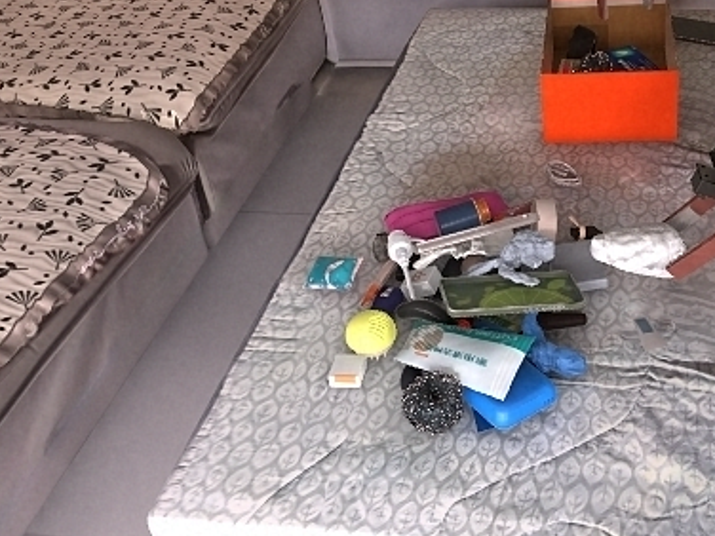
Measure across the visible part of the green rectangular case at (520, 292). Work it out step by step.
True span ~ 15.2 cm
Edge pixels: (443, 298), (579, 288)
Apparent span = sqrt((579 - 443)**2 + (298 - 288)**2) = 136 px
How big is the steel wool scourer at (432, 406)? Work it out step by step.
True span ~ 5.7 cm
Edge pixels: (432, 372), (432, 432)
Apparent span = 432 - 372 = 60 px
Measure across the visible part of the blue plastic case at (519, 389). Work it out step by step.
True span ~ 7.7 cm
Edge pixels: (477, 411), (547, 376)
Apparent span = sqrt((547 - 477)**2 + (411 - 376)**2) = 78 px
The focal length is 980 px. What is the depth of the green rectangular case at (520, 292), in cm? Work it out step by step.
Distance = focal length * true span / apparent span = 980 * 15.2 / 136 = 109.5 cm
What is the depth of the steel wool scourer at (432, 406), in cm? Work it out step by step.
Distance = focal length * true span / apparent span = 980 * 5.7 / 60 = 93.1 cm
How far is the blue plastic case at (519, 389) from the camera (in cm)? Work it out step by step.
Distance = focal length * true span / apparent span = 980 * 7.7 / 78 = 96.7 cm
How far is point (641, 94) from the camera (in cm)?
132.0
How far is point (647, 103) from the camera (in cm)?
132.8
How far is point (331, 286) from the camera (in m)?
1.134
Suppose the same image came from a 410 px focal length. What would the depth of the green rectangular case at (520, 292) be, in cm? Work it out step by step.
Distance = focal length * true span / apparent span = 410 * 15.2 / 136 = 45.8 cm
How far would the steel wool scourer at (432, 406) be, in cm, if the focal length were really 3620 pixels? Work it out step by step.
Distance = focal length * true span / apparent span = 3620 * 5.7 / 60 = 343.9 cm
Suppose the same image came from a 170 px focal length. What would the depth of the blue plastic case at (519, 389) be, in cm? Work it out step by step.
Distance = focal length * true span / apparent span = 170 * 7.7 / 78 = 16.8 cm
